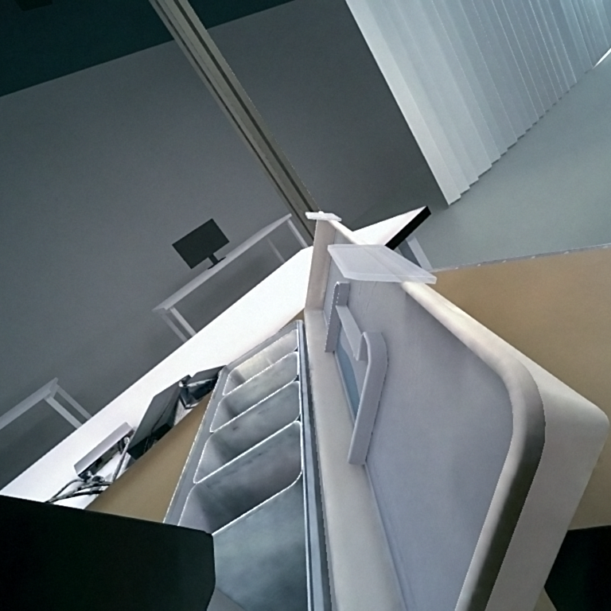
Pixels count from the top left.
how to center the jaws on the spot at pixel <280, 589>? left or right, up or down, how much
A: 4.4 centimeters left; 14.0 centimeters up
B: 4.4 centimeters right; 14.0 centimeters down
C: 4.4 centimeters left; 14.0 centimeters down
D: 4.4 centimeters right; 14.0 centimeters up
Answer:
C: 4.4 centimeters left; 14.0 centimeters down
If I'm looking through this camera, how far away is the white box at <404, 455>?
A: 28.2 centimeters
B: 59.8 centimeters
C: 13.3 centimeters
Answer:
C: 13.3 centimeters
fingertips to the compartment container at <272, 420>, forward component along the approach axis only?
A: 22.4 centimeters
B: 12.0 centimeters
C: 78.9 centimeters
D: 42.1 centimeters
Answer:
A: 22.4 centimeters
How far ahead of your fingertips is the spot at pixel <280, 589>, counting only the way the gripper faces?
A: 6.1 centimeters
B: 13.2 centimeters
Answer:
B: 13.2 centimeters
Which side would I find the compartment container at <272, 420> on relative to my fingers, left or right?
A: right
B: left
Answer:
B: left
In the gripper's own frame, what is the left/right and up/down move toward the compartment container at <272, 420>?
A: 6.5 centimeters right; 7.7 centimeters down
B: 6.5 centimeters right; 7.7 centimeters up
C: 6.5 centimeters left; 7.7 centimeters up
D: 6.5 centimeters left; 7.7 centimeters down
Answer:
D: 6.5 centimeters left; 7.7 centimeters down
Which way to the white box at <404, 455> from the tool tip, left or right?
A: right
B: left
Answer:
A: right
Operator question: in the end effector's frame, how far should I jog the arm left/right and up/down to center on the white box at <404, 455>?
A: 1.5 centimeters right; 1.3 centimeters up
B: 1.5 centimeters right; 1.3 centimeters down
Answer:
B: 1.5 centimeters right; 1.3 centimeters down
